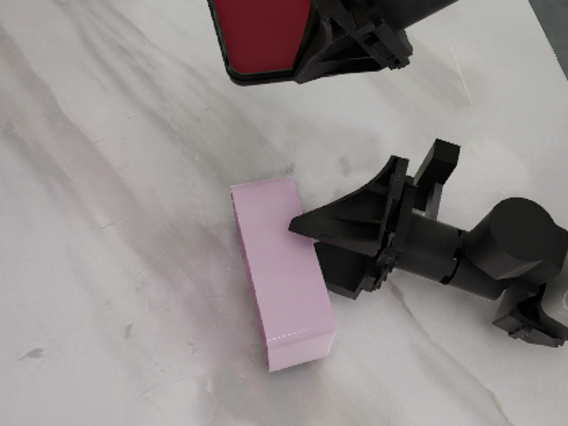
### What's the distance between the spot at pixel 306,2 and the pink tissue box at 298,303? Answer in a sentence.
That's roughly 11.1 inches.

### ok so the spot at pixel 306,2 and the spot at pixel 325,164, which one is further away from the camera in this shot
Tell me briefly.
Farther: the spot at pixel 325,164

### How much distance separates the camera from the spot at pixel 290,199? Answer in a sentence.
It's about 20.4 inches away.

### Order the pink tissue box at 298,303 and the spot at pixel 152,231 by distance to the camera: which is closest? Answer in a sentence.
The pink tissue box at 298,303 is closest.

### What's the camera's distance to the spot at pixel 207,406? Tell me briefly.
Roughly 21.1 inches.

